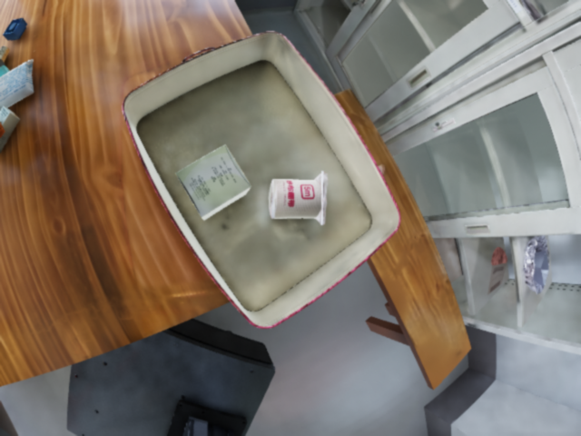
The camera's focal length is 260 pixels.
Query: checking depth order, the green medicine carton at pixel (211, 189) or the spot at (251, 71) nearer the camera?
Result: green medicine carton at pixel (211, 189)
Query: Give me the depth of the spot at (70, 126). [m] Number only.
Result: 0.221
Query: i need the depth for the spot at (568, 242)
[m] Number only.
Result: 0.611
Query: Which has more distance from the camera: the spot at (354, 233) or the spot at (536, 272)?
Result: spot at (536, 272)
Query: what depth is the spot at (24, 152) at
[m] Number only.
Result: 0.200
Query: How far is the spot at (223, 380) from where the picture was taken? [m] Number only.
Result: 0.559
